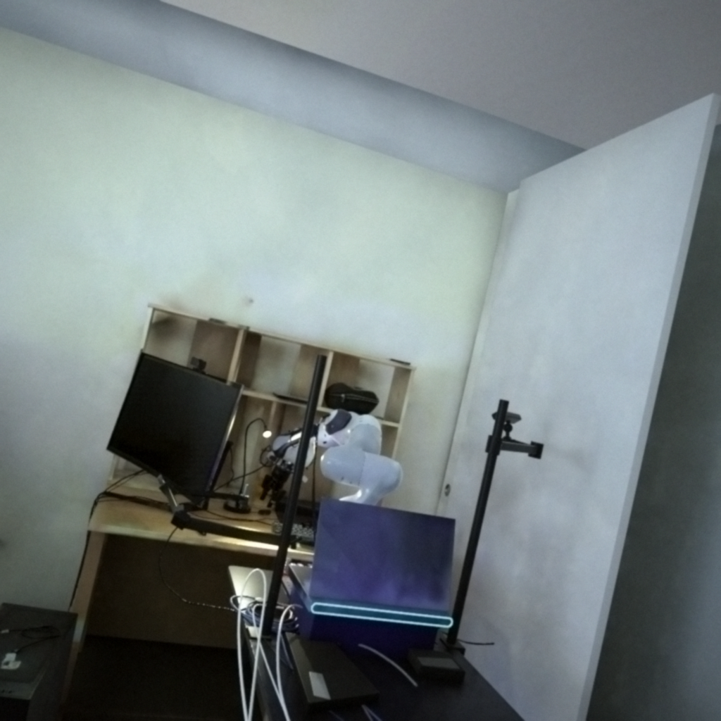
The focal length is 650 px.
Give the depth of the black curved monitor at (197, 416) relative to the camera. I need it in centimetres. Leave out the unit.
237
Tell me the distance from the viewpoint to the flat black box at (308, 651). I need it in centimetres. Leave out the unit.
154
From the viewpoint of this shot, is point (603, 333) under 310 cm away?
Yes
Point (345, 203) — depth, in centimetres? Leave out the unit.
321
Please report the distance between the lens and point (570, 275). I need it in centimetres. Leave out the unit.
260
